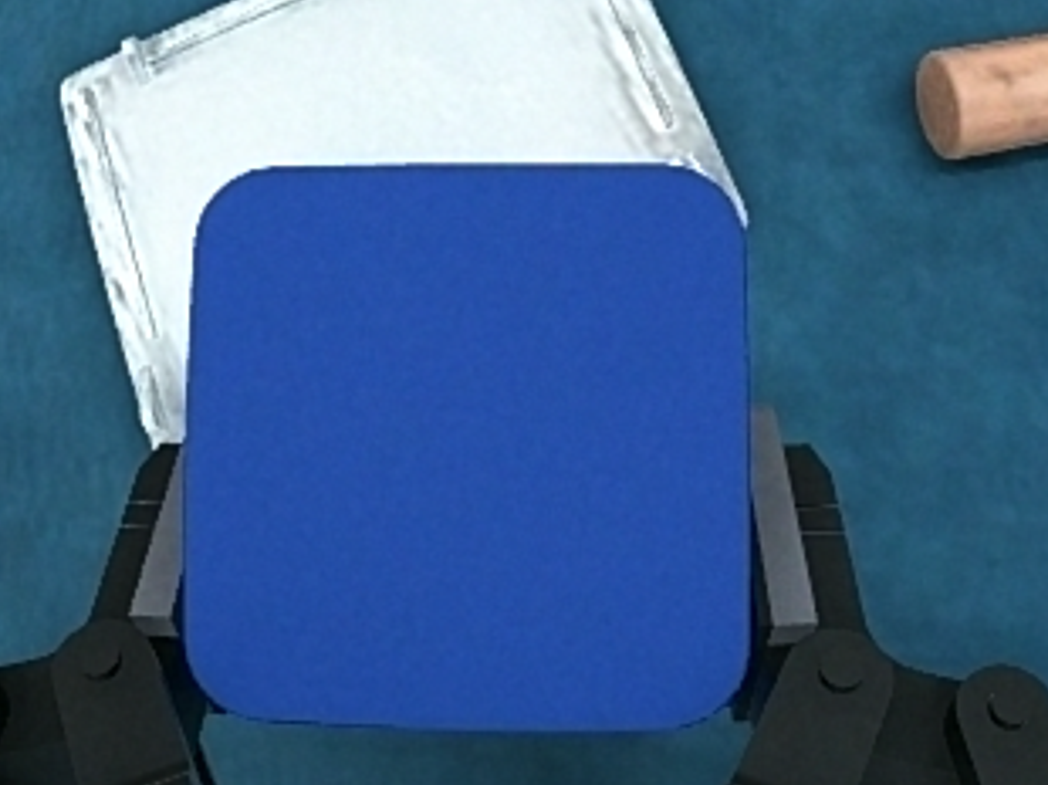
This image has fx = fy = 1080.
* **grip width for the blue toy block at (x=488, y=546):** 5.9 cm
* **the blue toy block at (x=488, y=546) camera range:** 10.9 cm
